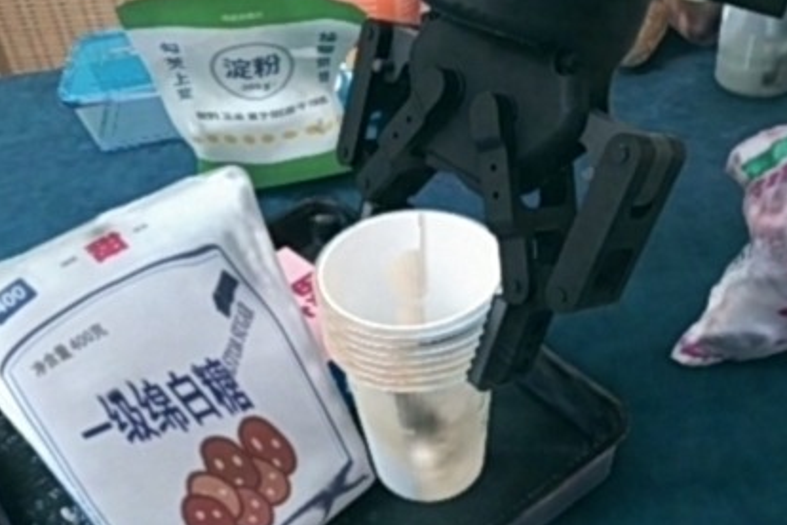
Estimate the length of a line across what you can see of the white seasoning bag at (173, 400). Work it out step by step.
Real size ≈ 12.4 cm
Opposite edges: (53, 472), (307, 321)
Apparent size = √((307 − 53)² + (472 − 321)²) = 295 px
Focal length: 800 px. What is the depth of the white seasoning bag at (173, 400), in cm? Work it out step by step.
Depth = focal length × real size / apparent size = 800 × 12.4 / 295 = 33.6 cm
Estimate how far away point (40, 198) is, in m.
0.658
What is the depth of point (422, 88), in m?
0.277
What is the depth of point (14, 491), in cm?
42.7
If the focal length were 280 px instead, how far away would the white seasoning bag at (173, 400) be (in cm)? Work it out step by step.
Depth = focal length × real size / apparent size = 280 × 12.4 / 295 = 11.8 cm
